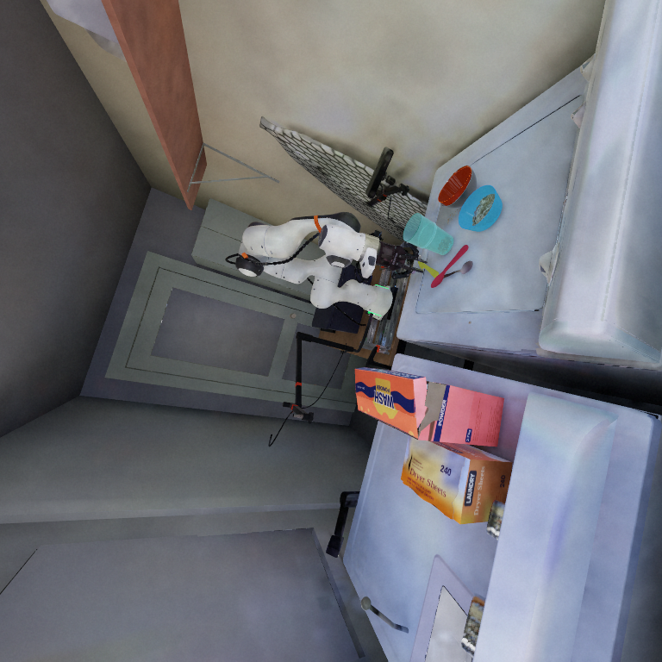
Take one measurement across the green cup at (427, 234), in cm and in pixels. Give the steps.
Real size ≈ 15.9 cm
Edges: (406, 224), (451, 246)
Size in pixels = √((451 - 406)² + (246 - 224)²) = 50 px
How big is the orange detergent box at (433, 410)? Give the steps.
Real size ≈ 31.3 cm
Edges: (356, 396), (500, 423)
Size in pixels = √((500 - 356)² + (423 - 396)²) = 147 px
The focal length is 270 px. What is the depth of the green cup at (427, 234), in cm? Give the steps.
Distance = focal length · real size / size in pixels = 270 · 15.9 / 50 = 85.9 cm
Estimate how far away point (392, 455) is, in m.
0.836
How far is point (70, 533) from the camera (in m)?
0.930
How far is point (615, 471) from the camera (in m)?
0.398
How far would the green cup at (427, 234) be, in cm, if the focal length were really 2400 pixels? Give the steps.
Distance = focal length · real size / size in pixels = 2400 · 15.9 / 50 = 763.2 cm
